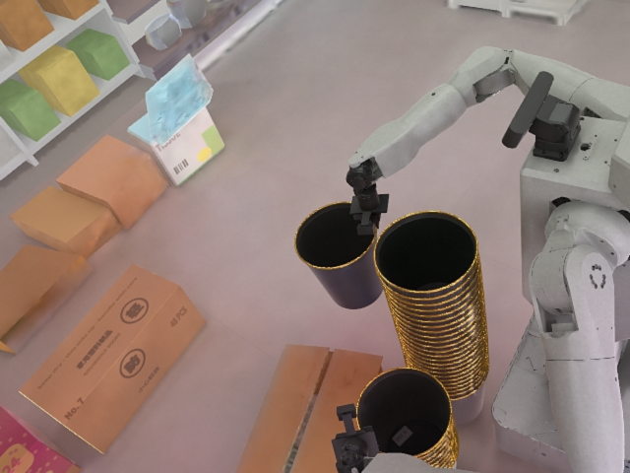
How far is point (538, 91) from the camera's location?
1.133 meters

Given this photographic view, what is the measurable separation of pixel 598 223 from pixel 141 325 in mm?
1679

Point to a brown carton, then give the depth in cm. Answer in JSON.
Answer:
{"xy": [39, 289], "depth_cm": 275.5}

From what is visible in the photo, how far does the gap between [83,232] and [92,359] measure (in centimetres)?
89.0

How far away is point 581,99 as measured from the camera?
134.0cm

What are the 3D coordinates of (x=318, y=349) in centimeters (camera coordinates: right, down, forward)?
(1.2, 38.7, 208.0)

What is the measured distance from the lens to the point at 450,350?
5.084ft

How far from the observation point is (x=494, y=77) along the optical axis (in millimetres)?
1539

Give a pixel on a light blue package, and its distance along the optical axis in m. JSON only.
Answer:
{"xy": [172, 95], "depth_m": 2.710}

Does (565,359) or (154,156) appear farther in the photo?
(154,156)

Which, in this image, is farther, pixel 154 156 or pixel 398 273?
pixel 154 156

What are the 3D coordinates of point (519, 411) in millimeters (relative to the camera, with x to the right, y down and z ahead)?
(572, 489, 1698)

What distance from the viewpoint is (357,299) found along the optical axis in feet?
5.973

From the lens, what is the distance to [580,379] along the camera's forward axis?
1024 millimetres

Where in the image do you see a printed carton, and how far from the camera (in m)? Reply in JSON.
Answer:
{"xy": [112, 377], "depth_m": 2.184}

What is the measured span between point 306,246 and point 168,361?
92.5 centimetres

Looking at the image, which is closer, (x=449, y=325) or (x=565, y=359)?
(x=565, y=359)

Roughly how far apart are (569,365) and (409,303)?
1.443ft

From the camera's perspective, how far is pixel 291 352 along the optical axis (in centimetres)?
212.5

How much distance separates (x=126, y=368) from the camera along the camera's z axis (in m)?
2.226
